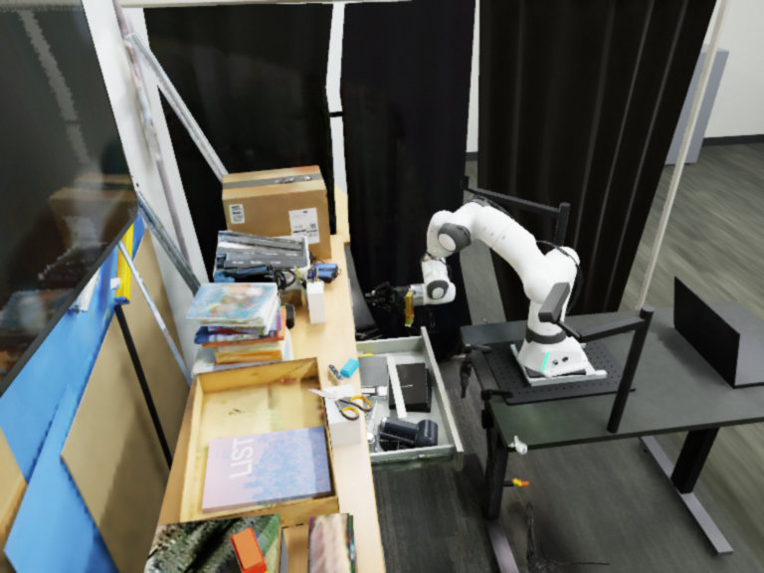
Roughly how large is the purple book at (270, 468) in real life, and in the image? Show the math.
Real size ~ 29.6 cm
Edge pixels: (206, 476), (327, 462)
Size in pixels = sqrt((327 - 206)**2 + (476 - 462)**2) = 122 px
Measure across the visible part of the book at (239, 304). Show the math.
Real size ~ 23.2 cm
Edge pixels: (191, 304), (272, 304)
Size in pixels = 272 - 191 = 81 px
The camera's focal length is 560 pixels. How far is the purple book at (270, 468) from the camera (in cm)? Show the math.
Depth = focal length * real size / size in pixels = 560 * 29.6 / 122 = 135.9 cm
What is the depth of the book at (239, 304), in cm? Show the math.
Depth = focal length * real size / size in pixels = 560 * 23.2 / 81 = 160.4 cm
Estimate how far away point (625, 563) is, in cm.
217.1
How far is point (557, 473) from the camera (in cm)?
253.4
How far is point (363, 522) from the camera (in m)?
1.274
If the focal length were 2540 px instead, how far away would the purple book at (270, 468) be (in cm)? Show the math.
Depth = focal length * real size / size in pixels = 2540 * 29.6 / 122 = 616.3 cm
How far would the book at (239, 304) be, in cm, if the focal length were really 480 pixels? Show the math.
Depth = focal length * real size / size in pixels = 480 * 23.2 / 81 = 137.5 cm
